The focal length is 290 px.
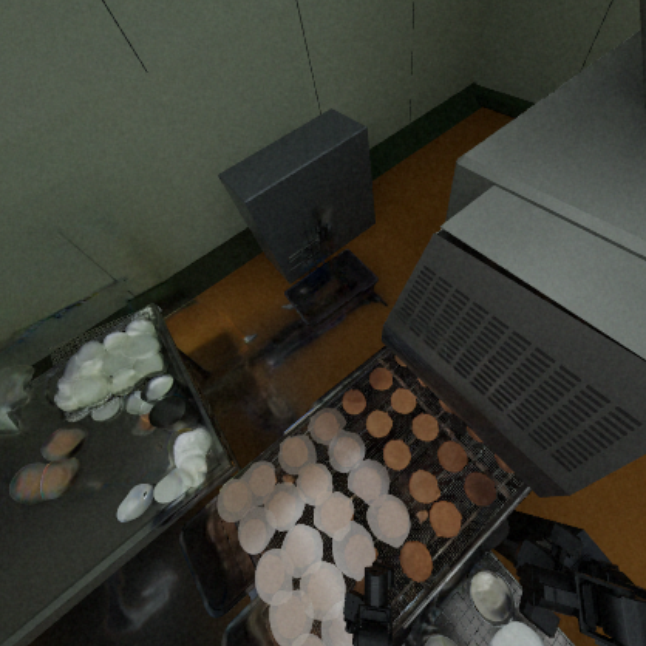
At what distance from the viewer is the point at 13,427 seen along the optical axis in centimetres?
160.5

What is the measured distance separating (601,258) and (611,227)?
0.273ft

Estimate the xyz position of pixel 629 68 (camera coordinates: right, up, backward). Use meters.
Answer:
(1.060, 0.879, -0.855)

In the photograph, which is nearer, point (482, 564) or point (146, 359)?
point (482, 564)

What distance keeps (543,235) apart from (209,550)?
1.603 metres

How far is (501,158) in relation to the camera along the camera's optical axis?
2.633 feet

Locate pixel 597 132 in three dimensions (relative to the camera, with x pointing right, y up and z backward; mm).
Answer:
(825, 576, -764)

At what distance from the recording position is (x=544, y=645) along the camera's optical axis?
930mm

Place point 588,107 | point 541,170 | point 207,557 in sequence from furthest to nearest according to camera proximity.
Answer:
point 207,557, point 588,107, point 541,170

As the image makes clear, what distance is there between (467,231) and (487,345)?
1.033ft

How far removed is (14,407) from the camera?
169.6 centimetres

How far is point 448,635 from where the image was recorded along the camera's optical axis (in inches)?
37.22

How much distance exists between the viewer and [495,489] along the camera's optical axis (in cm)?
88.5

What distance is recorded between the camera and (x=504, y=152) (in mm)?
811

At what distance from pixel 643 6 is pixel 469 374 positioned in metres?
0.992

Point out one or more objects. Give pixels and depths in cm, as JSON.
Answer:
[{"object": "white disc", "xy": [190, 472], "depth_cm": 129.6}, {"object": "round disc", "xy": [299, 462], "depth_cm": 105.9}]

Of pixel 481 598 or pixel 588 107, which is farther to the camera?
pixel 481 598

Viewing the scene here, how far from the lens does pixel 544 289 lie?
0.628 m
